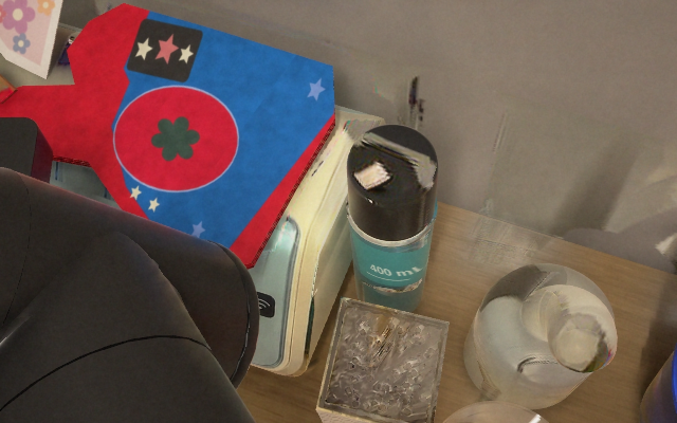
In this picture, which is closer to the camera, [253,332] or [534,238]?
[253,332]

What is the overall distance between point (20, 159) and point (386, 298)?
0.919 ft

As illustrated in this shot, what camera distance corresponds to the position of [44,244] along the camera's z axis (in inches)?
7.32

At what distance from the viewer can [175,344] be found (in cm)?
18.5

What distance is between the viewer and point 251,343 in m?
0.259

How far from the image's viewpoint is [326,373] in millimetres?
461

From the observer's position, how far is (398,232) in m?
0.412

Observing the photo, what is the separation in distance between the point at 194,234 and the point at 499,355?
0.225 metres

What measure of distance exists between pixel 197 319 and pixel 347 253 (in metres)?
0.291

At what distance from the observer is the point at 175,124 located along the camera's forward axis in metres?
0.455

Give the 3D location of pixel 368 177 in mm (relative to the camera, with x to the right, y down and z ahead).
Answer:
(17, -19, 379)

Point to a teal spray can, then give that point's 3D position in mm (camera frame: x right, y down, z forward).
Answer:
[388, 264], at (34, 36, 457)

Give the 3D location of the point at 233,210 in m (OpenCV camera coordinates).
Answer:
(-0.067, 0.000, 0.430)

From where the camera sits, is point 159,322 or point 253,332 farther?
point 253,332

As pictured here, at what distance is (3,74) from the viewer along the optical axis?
501mm

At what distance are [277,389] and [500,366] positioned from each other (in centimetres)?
18.3

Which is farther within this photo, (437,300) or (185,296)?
(437,300)

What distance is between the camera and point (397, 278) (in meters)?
0.480
